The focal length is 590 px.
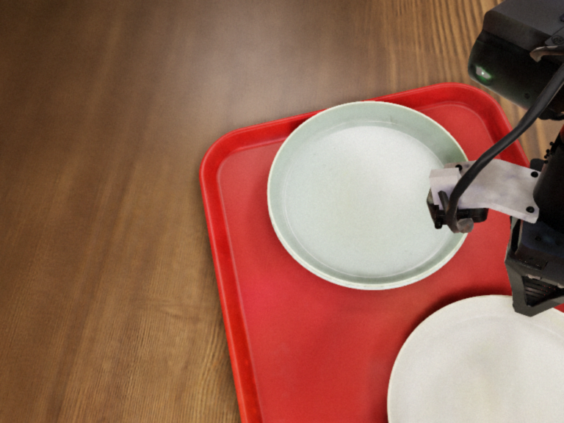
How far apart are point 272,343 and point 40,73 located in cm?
41.1

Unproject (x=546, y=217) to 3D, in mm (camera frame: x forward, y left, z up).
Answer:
(399, -178, -4)

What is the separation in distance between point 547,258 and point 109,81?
0.48 metres

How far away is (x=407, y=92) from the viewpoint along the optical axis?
59.0 cm

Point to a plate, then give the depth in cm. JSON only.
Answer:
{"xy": [345, 285], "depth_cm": 49.3}

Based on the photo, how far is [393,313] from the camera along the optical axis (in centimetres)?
50.3

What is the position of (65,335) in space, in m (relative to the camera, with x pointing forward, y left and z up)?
(0.519, 0.190, -0.109)

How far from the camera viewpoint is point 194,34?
674mm

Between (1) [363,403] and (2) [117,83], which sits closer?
(1) [363,403]

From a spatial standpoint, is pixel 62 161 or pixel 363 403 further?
pixel 62 161

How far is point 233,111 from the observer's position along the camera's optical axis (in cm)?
61.9

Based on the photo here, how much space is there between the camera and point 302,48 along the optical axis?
65.2cm

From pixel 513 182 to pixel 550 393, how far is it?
0.17 metres

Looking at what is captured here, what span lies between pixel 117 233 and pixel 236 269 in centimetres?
12.3

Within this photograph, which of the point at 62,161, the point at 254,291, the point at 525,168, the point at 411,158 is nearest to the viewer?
the point at 525,168

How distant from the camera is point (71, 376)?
502mm

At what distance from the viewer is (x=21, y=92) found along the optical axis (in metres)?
0.65

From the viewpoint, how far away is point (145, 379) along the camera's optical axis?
0.50 metres
